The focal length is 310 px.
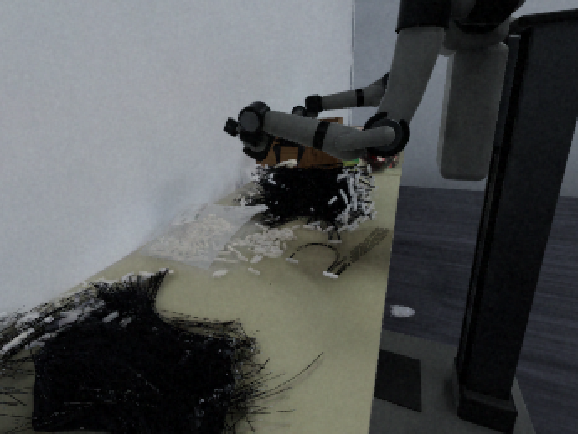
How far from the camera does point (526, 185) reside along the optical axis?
0.735 m

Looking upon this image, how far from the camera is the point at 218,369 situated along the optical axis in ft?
1.370

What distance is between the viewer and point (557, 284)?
1.957m

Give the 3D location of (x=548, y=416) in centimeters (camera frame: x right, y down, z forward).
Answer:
(86.3, 65.9, 123.4)

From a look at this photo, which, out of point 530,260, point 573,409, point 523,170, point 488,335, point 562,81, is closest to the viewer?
point 562,81

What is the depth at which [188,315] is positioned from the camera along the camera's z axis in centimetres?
54.3

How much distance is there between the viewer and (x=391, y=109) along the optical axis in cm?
59.2

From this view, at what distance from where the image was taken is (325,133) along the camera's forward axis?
0.637 meters

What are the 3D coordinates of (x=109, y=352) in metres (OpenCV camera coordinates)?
(-0.250, 0.178, 0.416)

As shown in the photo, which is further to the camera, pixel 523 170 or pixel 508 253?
pixel 508 253

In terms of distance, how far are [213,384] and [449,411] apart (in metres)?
0.898

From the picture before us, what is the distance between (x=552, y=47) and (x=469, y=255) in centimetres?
184.5

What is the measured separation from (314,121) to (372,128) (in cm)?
12.1

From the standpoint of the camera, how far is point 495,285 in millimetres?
844

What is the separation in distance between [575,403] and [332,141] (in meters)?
1.374

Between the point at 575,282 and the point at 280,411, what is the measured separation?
2.252 meters

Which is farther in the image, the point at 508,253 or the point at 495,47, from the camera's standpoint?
the point at 508,253

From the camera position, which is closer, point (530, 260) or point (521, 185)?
point (521, 185)

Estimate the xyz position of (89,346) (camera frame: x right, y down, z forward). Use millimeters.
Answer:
(-283, 173, 421)

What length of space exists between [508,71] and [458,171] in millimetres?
219

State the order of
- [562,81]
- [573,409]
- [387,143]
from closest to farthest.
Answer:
[387,143], [562,81], [573,409]

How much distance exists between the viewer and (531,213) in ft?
2.476

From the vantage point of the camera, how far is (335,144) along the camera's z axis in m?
0.636
